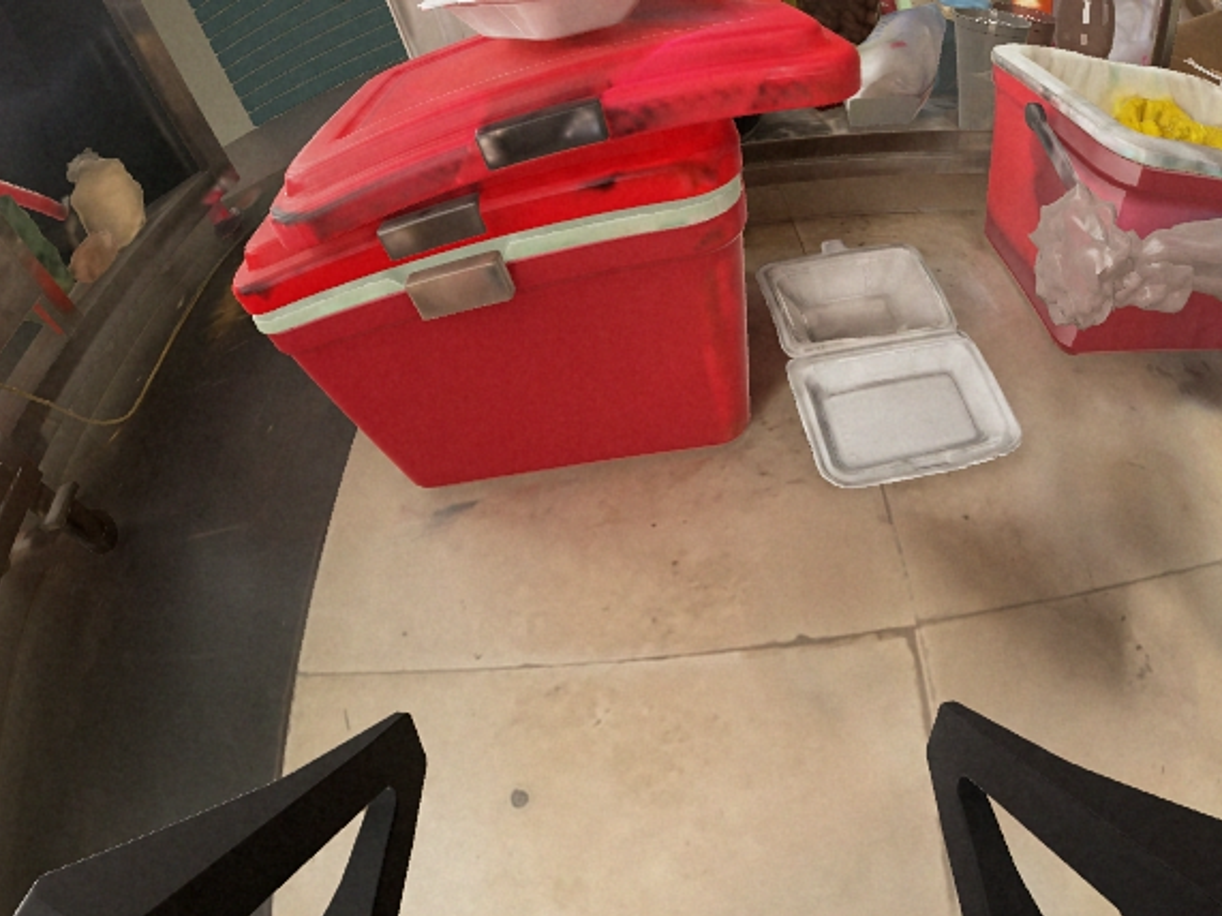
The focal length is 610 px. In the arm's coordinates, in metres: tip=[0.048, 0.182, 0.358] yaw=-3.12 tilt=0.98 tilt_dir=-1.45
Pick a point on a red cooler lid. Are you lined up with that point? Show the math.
Red cooler lid: pixel (666, 56)
Spot straight below the gripper: (748, 818)
Error right in the picture ≈ 0.007 m (as if seen from straight overhead; perspective puts the point's pixel left of the landing spot)
Error up in the picture ≈ 0.287 m
Picture right, in the arm's axes = (cos(yaw), sin(yaw)) = (cos(-3.12), sin(-3.12)) = (-1.000, -0.022)
Picture up, in the arm's axes = (-sin(yaw), cos(yaw)) = (0.022, -1.000)
Move = error right × picture right + error up × picture up = 0.007 × (-1.000, -0.022) + 0.287 × (0.022, -1.000) = (-0.001, -0.287) m
New position = tip + move = (0.048, 0.182) + (-0.001, -0.287) = (0.047, -0.105) m
Distance to move = √((-0.001)² + (-0.287)²) = 0.287 m
Lined up (within 0.02 m)? 0.287 ≥ 0.02, so no
